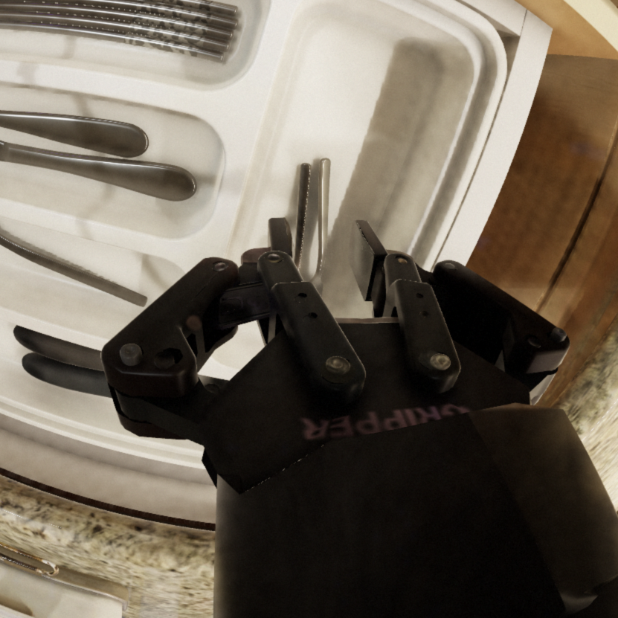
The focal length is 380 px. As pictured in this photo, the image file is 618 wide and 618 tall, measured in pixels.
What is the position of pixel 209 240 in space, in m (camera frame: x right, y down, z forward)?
(-0.043, -0.029, 0.156)

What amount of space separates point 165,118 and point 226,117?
0.04 m

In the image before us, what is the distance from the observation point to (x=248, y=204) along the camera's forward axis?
18.1 centimetres

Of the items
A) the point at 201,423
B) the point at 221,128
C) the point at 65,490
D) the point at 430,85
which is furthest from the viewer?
the point at 65,490

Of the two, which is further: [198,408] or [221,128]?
[221,128]

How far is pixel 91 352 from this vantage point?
0.20 m

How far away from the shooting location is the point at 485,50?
0.12 m

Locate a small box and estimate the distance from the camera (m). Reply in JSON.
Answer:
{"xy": [14, 588], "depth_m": 0.183}

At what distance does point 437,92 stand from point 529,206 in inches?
7.12

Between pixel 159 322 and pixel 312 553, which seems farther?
pixel 159 322

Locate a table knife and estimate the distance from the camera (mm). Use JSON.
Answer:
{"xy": [178, 178], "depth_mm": 164}

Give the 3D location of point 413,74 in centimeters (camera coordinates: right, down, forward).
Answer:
(5.6, -11.2, 15.6)

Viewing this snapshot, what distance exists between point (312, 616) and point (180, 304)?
0.08m

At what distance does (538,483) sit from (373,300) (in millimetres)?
110

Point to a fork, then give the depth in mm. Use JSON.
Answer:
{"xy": [91, 138], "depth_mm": 144}

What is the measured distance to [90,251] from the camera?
0.18m

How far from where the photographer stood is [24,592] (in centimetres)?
18.6

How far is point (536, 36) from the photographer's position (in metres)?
0.12

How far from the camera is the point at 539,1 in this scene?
9.5 cm

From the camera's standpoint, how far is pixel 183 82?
0.13 m
